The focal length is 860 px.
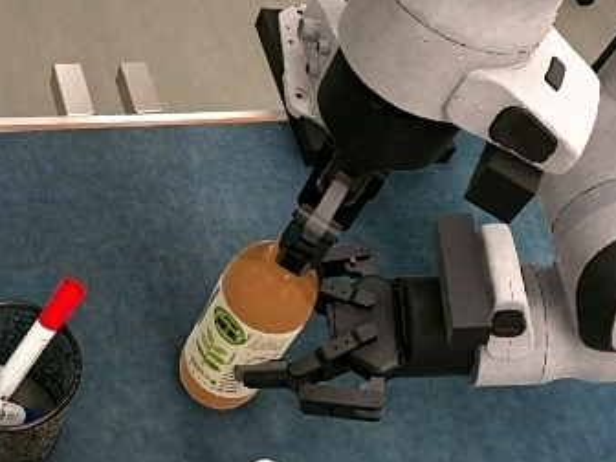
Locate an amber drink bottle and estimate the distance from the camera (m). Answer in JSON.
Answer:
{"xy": [233, 325], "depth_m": 0.583}

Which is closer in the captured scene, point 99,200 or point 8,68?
point 99,200

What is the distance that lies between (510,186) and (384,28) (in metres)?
0.093

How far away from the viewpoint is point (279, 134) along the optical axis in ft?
2.861

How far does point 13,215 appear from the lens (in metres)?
0.715

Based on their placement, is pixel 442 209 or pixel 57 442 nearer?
pixel 57 442

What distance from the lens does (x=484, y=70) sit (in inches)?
14.47

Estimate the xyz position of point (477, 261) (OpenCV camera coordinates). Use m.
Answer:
(0.114, 0.020, 0.581)

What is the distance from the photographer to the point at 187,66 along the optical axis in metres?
1.947

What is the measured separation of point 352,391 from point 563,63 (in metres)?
0.286

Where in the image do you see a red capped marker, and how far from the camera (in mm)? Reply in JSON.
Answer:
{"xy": [0, 389], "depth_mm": 567}

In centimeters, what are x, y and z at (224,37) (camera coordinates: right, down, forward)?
(-20.1, -46.6, 204.7)

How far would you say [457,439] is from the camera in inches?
29.06

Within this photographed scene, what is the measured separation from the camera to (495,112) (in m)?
0.383

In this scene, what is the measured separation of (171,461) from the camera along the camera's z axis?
0.644 meters

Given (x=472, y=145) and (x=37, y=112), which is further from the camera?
(x=37, y=112)

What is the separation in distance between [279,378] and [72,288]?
158 mm

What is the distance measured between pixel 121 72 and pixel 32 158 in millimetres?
185

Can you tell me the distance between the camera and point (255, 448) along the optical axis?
672mm
